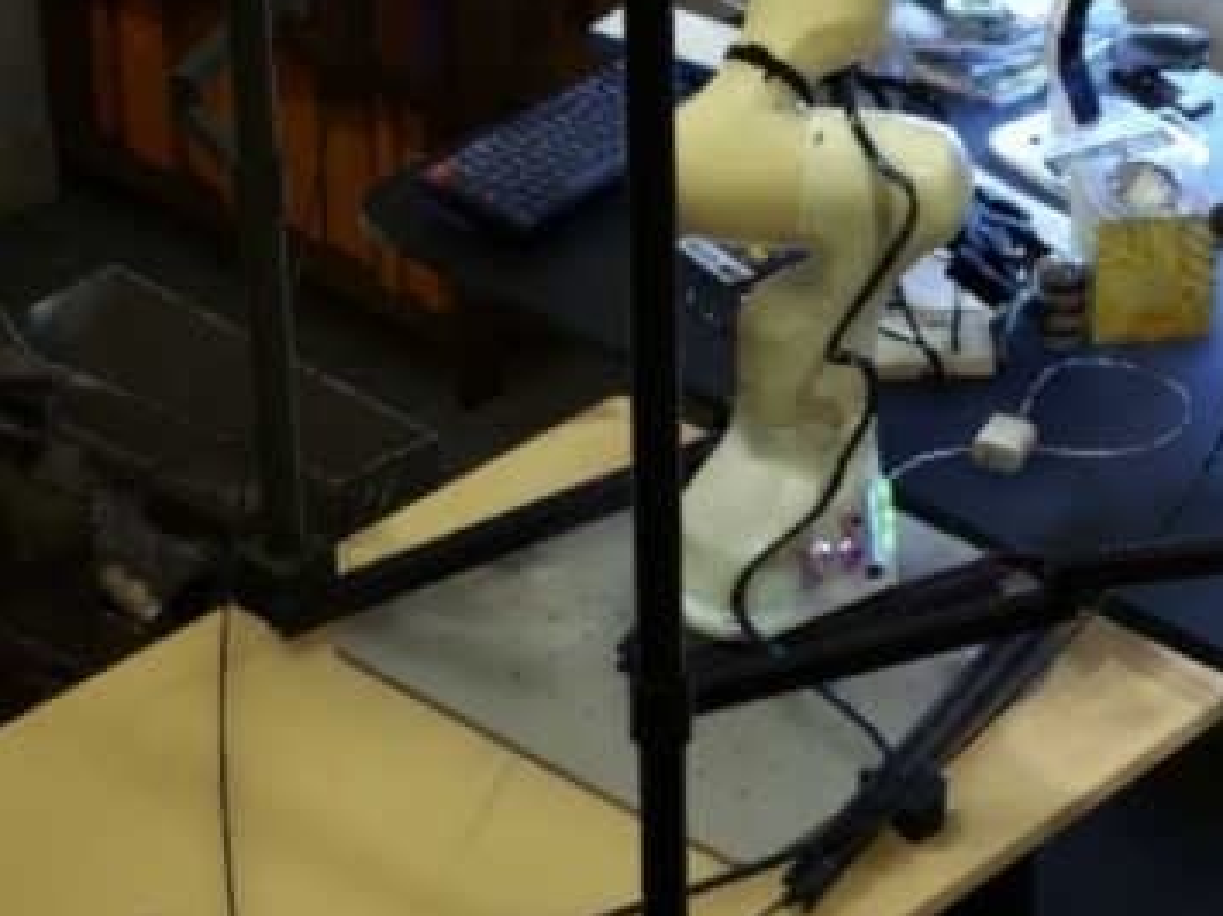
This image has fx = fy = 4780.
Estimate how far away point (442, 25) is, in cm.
544.6
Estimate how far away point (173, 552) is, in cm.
493.8
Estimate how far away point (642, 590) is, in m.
3.20
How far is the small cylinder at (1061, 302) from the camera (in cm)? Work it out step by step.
Real size ≈ 8.4 cm
Opposite edges: (1061, 255), (1061, 346)
Size in pixels = 346 − 255 = 91 px
Distance = focal length × real size ÷ size in pixels = 4780 × 8.4 ÷ 91 = 441.2 cm
